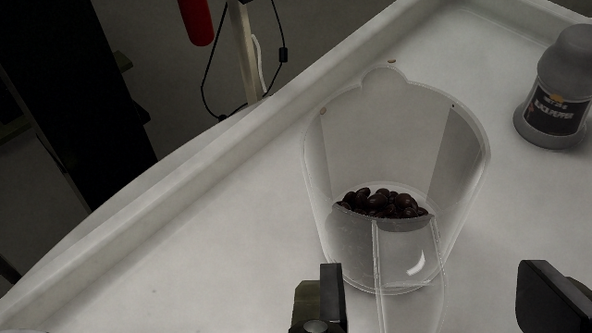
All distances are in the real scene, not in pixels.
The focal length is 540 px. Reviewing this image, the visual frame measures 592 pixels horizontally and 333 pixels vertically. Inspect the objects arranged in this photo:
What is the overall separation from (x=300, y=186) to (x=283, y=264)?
5.3 centimetres

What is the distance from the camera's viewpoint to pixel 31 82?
36.1 cm

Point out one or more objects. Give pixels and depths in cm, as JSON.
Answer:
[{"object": "grey shaker", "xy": [553, 89], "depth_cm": 30.7}, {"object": "transparent container", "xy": [444, 172], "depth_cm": 27.9}]

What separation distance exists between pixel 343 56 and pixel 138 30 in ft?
4.585

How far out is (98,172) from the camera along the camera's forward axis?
0.446 meters

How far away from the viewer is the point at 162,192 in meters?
0.307

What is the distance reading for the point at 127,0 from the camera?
1723mm

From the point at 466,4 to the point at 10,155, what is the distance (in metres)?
1.248

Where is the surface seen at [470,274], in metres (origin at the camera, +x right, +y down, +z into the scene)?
(0.093, 0.058, 0.288)

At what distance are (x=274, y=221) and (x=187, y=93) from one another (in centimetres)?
118.2

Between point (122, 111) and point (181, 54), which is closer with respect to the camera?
point (122, 111)

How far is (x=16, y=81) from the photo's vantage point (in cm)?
35.3

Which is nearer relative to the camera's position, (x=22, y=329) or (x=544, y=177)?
(x=22, y=329)

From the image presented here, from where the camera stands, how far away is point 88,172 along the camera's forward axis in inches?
17.27

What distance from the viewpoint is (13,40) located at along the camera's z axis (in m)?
0.337

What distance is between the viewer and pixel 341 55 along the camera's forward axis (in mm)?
366

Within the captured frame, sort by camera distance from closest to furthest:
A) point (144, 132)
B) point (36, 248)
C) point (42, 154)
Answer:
point (144, 132) → point (36, 248) → point (42, 154)

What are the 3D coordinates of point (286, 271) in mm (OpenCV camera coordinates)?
(-5, 57, 295)
